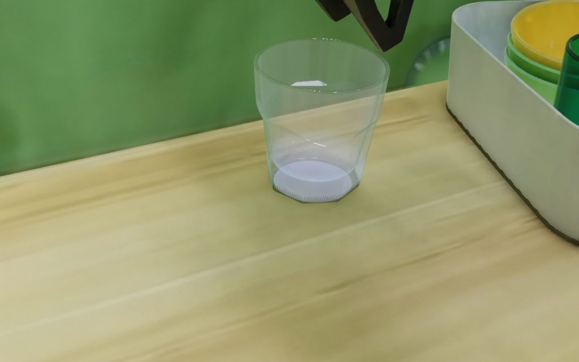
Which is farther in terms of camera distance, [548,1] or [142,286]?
[548,1]

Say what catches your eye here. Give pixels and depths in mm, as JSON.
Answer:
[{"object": "clear cup", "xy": [328, 124], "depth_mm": 456}, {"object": "green bowl", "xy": [528, 68], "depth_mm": 559}]

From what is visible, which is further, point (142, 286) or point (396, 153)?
point (396, 153)

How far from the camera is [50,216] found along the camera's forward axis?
475mm

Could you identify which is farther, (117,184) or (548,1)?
(548,1)

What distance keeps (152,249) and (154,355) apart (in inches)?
3.45

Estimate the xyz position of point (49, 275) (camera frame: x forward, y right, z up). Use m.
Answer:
(0.427, -0.135, -0.053)

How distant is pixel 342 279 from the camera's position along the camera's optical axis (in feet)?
1.43

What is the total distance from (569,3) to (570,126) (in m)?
0.22

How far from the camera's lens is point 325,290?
428 millimetres

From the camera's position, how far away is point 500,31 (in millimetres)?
645

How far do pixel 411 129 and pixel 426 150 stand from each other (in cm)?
3.4

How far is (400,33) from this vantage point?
1.366 feet

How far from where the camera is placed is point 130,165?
53.1 centimetres

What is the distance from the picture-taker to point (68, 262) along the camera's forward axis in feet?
1.44

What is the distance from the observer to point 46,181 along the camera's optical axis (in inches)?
20.04

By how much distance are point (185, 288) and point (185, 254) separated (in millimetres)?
31

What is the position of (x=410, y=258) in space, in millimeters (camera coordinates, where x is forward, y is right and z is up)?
(457, 73, -47)
